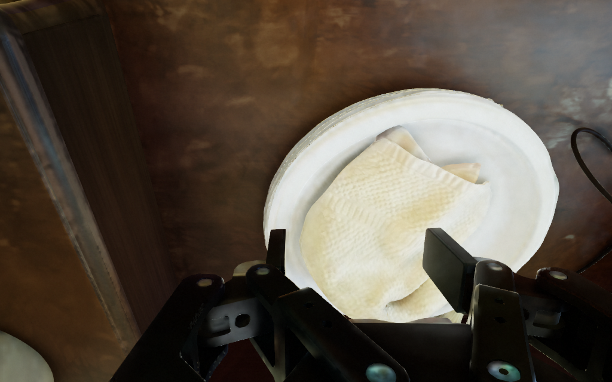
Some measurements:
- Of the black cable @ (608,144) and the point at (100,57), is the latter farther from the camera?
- No.
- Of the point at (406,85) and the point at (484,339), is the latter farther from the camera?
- No.
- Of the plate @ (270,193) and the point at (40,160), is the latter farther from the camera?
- No.
